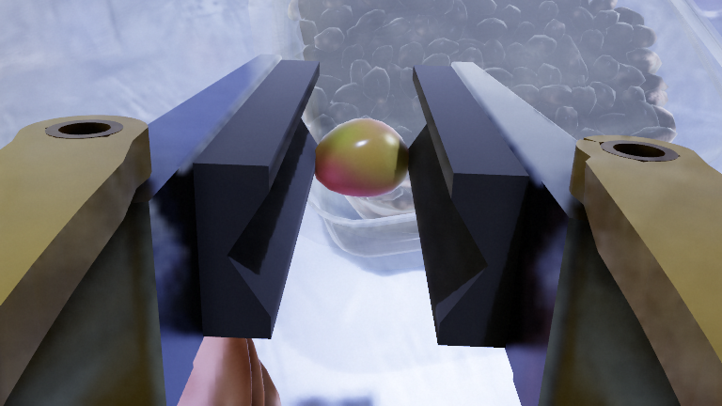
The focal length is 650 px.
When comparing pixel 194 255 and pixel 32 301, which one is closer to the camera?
pixel 32 301

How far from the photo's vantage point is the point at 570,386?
0.056m

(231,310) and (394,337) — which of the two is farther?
(394,337)

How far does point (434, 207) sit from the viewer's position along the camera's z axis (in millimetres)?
95

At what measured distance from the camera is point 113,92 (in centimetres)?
26.3

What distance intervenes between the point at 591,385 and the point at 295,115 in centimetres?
5.0

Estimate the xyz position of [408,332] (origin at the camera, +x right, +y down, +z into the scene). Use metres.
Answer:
(0.016, 0.043, 0.216)

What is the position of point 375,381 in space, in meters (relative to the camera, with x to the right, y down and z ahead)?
(0.005, 0.057, 0.208)

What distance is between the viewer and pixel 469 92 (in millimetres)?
102

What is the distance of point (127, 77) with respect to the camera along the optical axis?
0.267 metres

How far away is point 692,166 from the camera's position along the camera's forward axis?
5.0 centimetres

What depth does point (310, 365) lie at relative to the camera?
21.0cm

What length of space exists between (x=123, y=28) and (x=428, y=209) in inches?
8.98

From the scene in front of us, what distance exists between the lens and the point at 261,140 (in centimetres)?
7.2

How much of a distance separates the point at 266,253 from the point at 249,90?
1.11 inches

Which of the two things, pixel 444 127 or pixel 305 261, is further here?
pixel 305 261
